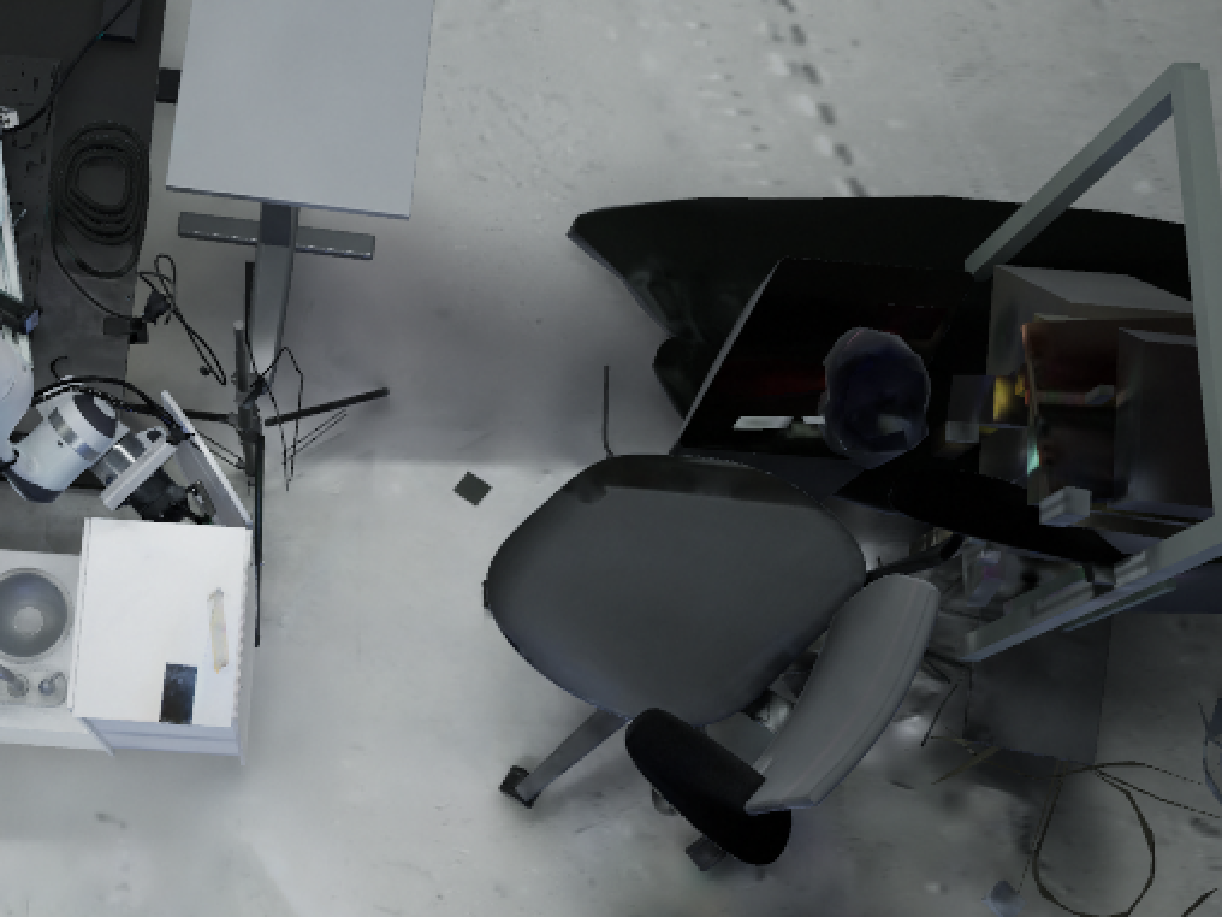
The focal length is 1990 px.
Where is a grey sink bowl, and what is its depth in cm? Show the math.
Pixel: (37, 598)
Endpoints: (24, 568), (24, 663)
Span in the image = 663 − 568 = 95 px
Actual span ≈ 16.4 cm
Depth = focal length × actual span ÷ span in the image = 1990 × 16.4 ÷ 95 = 343.5 cm
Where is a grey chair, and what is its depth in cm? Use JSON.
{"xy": [604, 605], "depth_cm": 339.3}
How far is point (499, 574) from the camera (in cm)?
340.3
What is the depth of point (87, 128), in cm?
332.4
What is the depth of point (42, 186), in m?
3.297
